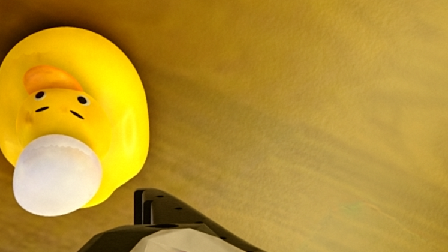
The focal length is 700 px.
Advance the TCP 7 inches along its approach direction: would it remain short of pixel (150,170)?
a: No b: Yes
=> a
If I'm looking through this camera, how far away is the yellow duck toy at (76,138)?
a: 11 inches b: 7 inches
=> b
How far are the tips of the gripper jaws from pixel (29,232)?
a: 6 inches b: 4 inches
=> b
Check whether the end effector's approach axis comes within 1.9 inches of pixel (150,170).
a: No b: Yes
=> b
